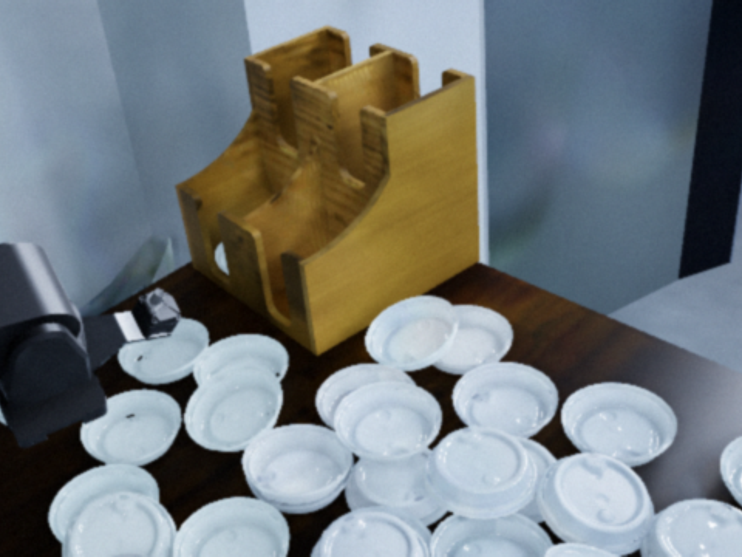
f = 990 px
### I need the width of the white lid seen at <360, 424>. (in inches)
I'd estimate 3.5 inches.

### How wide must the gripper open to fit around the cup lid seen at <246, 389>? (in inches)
I'd say 3.6 inches.

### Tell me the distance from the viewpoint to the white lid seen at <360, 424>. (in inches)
Approximately 33.5 inches.

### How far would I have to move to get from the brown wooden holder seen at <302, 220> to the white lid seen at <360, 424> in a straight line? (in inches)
Estimated: 10.5 inches.

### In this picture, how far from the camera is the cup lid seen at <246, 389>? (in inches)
That's 35.5 inches.

